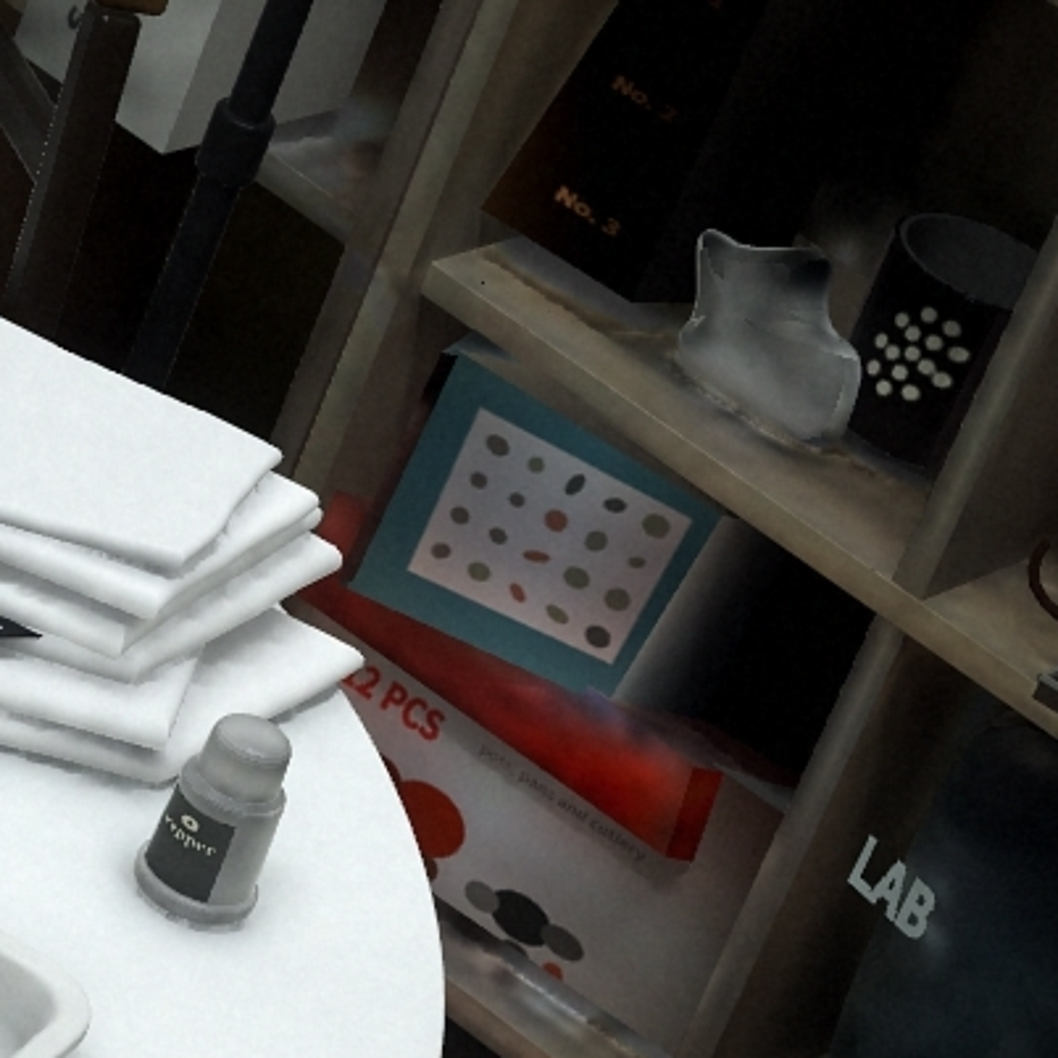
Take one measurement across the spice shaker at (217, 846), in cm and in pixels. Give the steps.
Physical size ≈ 3.9 cm
Edge pixels: (158, 823), (262, 865)
Size in the image = √((262 - 158)² + (865 - 823)²) = 112 px
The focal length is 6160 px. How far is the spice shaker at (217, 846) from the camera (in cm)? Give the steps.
Depth = focal length × physical size / size in the image = 6160 × 3.9 / 112 = 214.5 cm
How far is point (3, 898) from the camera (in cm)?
213.1
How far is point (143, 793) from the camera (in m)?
2.218
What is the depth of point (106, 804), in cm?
220.4
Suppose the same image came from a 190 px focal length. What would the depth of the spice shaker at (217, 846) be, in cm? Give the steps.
Depth = focal length × physical size / size in the image = 190 × 3.9 / 112 = 6.6 cm
